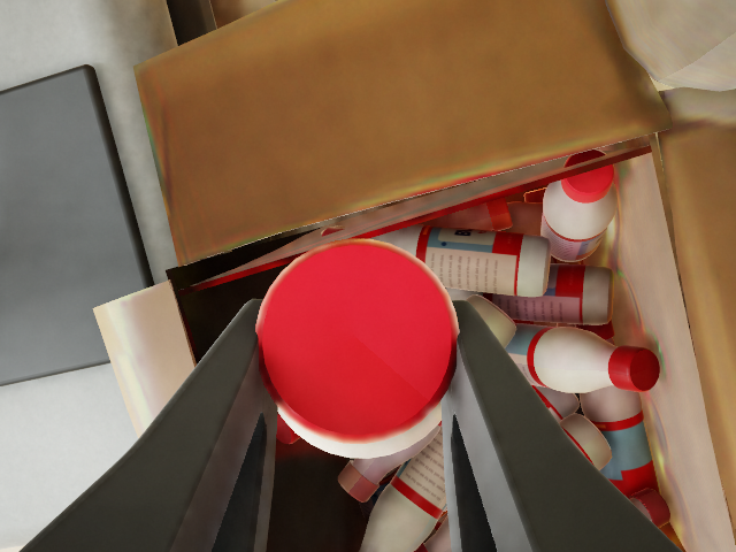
Depth-wise, which is further back, the spot at pixel (446, 8) or the spot at pixel (276, 480)?
spot at pixel (276, 480)
The spot at pixel (330, 390) is how far from the camera, in metres? No need to be exact. Digits only.
0.08
So which is further, the spot at pixel (311, 306) or the spot at pixel (199, 244)?
spot at pixel (199, 244)
